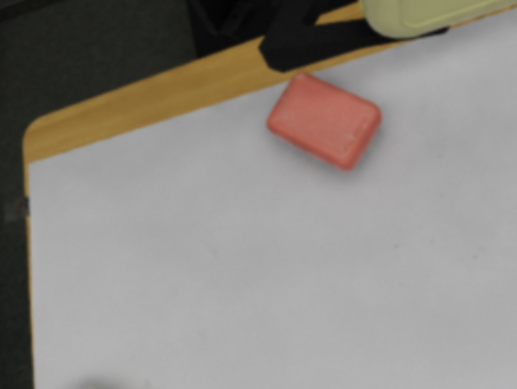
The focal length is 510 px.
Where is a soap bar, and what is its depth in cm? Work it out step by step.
Pixel: (328, 115)
Opposite edges: (279, 98), (370, 143)
Size in pixels = sqrt((370 - 279)**2 + (143 - 98)**2) = 102 px
Actual size ~ 7.8 cm
Distance = focal length * actual size / size in pixels = 510 * 7.8 / 102 = 39.0 cm
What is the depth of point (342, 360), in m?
0.355
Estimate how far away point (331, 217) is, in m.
0.386
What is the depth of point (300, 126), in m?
0.382
